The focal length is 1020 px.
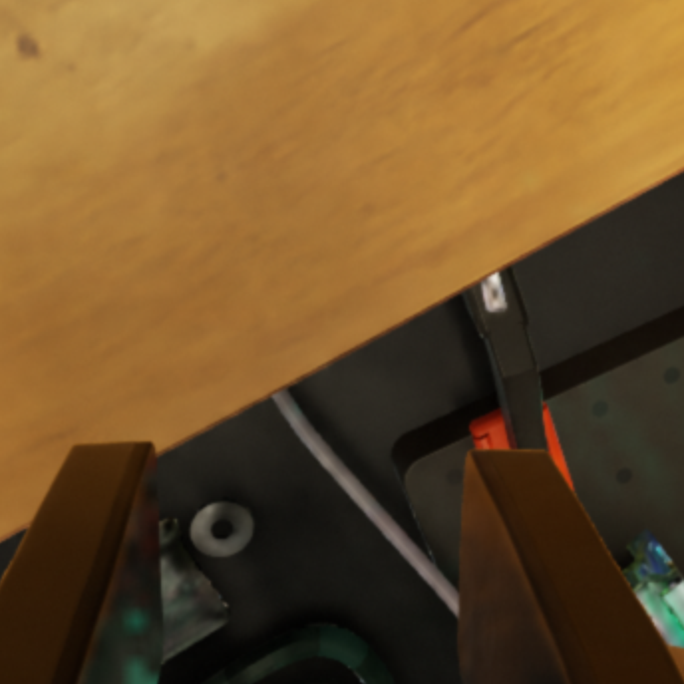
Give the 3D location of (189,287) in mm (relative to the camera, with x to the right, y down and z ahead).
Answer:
(-30, -11, 197)

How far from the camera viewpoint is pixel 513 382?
0.922 ft

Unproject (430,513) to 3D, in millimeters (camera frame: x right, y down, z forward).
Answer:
(27, 53, 327)

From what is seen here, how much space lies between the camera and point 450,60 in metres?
0.194

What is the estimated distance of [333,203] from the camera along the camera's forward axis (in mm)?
198

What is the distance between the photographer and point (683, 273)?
1.095 ft

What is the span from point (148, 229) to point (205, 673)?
0.198 m

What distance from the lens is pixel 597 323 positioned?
1.092 ft

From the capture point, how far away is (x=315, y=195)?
197mm

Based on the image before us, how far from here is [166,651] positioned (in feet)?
1.079

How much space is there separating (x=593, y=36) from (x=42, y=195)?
11.2 cm

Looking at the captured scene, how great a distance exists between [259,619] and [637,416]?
0.452 ft

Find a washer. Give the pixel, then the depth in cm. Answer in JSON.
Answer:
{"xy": [197, 525], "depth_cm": 32.3}

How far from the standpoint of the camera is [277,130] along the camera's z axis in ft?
0.627
